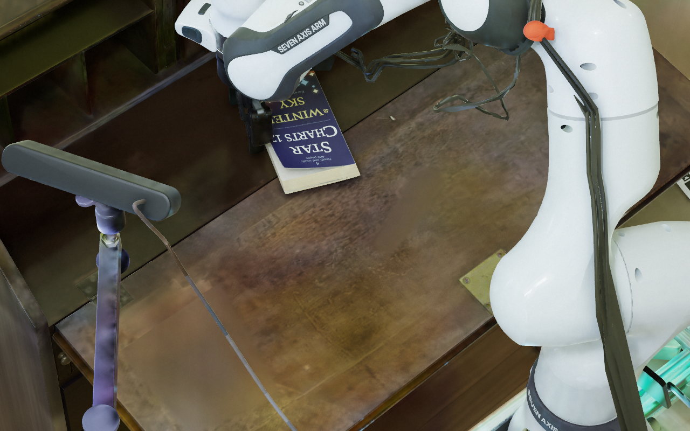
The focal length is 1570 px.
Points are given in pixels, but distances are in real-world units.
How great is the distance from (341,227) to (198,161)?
21.5cm

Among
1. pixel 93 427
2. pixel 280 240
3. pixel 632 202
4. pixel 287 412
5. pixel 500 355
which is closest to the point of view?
pixel 93 427

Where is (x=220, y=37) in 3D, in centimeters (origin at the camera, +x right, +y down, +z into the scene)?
(-15.4, -22.1, 195.1)

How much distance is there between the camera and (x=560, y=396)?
5.666 ft

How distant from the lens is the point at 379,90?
7.217ft

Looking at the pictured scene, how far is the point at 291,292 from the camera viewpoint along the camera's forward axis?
6.597ft

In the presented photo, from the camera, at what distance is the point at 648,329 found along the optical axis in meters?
1.61

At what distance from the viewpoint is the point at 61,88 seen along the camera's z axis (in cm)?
216.5

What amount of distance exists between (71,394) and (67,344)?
0.16m

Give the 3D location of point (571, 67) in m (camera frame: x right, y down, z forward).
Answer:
(0.218, -0.143, 1.517)

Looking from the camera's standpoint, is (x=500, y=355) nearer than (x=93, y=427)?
No

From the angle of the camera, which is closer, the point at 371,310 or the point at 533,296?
the point at 533,296

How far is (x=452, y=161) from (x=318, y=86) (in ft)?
0.69

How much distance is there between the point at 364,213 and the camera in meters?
2.09

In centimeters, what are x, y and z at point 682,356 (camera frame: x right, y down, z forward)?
(42.6, 17.9, 198.2)

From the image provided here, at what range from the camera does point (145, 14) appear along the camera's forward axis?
208.5 cm

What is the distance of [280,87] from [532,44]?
376 millimetres

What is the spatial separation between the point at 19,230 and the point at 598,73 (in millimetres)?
856

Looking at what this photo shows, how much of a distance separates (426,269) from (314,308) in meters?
0.16

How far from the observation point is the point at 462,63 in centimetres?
224.1

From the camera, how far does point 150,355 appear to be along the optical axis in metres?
1.94

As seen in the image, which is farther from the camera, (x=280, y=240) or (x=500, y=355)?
(x=500, y=355)

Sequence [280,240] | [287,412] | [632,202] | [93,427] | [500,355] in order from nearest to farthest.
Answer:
[93,427], [632,202], [287,412], [280,240], [500,355]
